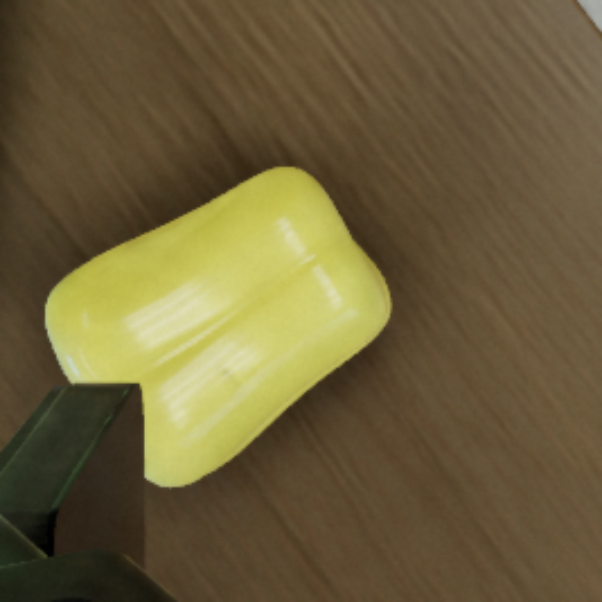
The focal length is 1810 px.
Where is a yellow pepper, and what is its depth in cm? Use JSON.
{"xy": [163, 310], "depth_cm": 31.5}
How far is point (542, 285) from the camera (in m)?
0.355
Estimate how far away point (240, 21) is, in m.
0.355
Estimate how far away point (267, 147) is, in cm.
35.6
